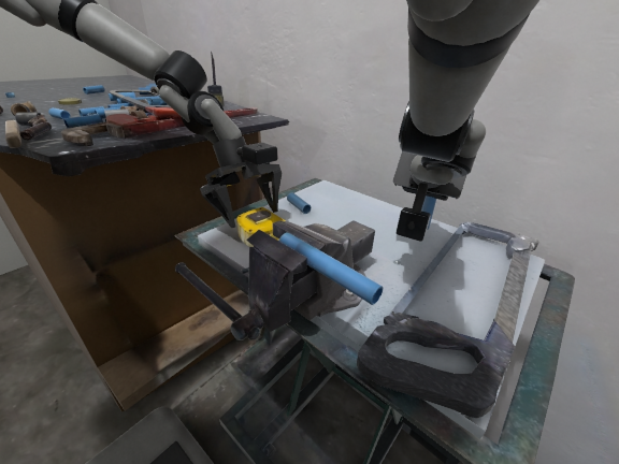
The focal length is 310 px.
Between the blue pipe at (327, 262) and the orange handled hacksaw at (170, 112), the lens is nearest to the blue pipe.
The distance between the lens and the large red pipe wrench at (139, 125) is 0.623 m.
Seen from the camera, the black handled hacksaw at (461, 391) lies at a depth of 0.313 m.
Subtracting the depth of the point at (425, 281) from that of the point at (14, 421) gives 0.546 m.
